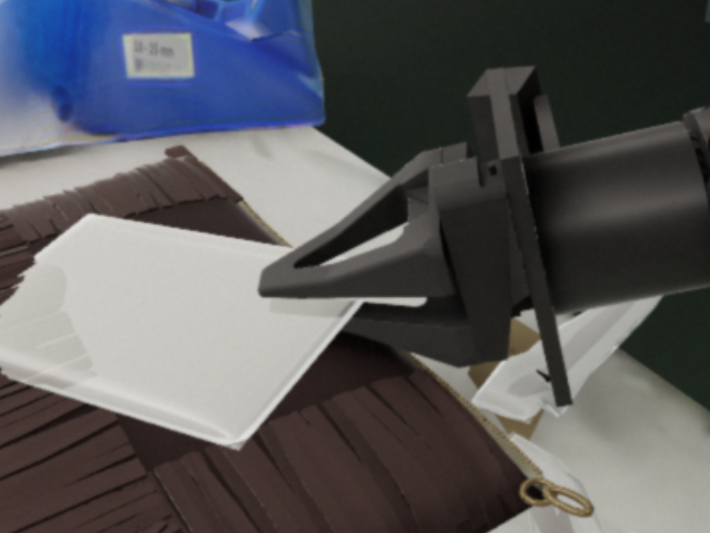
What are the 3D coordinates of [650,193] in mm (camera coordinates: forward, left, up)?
(314, -93, 23)

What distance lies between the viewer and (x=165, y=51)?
22.78 inches

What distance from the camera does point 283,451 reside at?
1.062ft

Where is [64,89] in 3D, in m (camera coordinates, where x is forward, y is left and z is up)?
(0.579, 0.171, 0.104)

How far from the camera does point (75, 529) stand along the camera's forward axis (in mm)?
298

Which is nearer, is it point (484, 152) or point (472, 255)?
point (472, 255)

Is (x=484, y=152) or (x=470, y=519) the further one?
(x=484, y=152)

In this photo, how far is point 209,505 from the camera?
310mm

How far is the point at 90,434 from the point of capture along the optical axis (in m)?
0.330

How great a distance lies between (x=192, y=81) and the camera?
1.925 feet

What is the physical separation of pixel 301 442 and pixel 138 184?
208 mm

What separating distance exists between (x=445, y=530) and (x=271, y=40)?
1.185ft

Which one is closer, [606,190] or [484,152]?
[606,190]

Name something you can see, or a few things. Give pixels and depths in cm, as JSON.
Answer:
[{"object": "small white pouch", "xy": [125, 304], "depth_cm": 37.1}, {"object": "blue tape dispenser", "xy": [95, 60], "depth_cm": 57.6}]

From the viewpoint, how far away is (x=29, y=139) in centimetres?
58.1

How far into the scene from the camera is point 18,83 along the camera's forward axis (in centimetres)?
57.1

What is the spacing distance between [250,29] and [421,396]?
317 millimetres

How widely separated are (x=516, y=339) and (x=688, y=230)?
0.117 m
